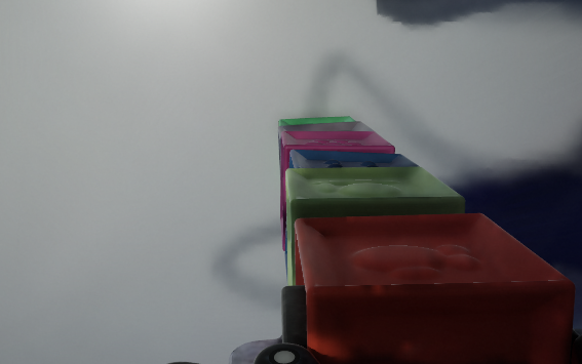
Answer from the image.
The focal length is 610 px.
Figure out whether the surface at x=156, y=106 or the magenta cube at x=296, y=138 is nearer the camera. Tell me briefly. Looks like the magenta cube at x=296, y=138.
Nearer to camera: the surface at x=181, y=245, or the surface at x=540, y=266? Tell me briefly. Going with the surface at x=540, y=266.
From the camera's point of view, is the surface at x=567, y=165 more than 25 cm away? yep
